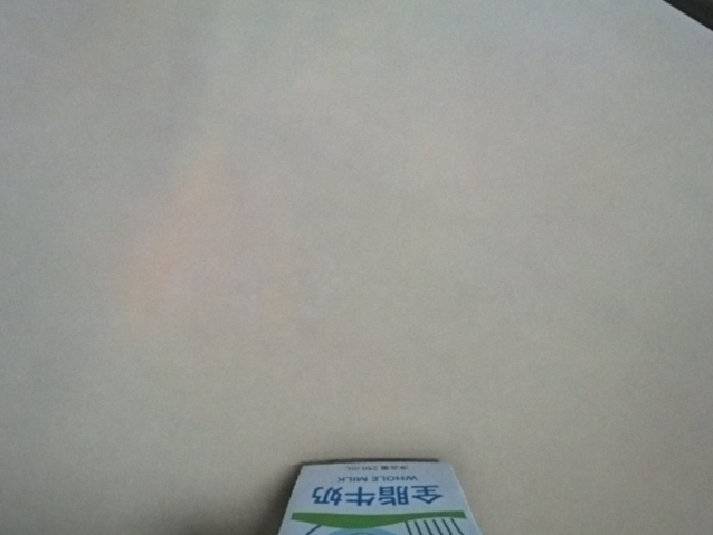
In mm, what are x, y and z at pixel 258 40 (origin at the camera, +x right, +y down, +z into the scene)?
(-43, -100, 231)

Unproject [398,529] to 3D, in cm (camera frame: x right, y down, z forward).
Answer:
(1.4, 8.4, 17.1)

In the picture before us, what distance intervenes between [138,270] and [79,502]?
108mm

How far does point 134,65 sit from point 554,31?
18.4cm

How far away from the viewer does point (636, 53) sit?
8.70 inches

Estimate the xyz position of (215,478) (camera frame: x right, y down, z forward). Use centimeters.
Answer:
(-6.3, 9.4, 23.9)

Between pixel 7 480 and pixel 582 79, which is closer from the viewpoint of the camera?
pixel 582 79

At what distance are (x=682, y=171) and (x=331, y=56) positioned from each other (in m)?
0.159

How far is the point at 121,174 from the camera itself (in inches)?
9.32

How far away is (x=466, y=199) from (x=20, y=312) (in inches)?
8.10

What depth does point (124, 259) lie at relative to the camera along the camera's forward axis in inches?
9.37

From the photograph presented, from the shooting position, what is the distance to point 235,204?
0.234 m

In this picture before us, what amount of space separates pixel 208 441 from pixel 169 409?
0.023 meters

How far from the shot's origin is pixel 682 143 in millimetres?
221

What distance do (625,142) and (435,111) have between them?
0.082 meters

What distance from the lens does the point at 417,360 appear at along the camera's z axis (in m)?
0.231

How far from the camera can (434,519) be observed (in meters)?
0.175

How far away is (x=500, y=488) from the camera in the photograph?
0.231m

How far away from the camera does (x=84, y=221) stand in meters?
0.239
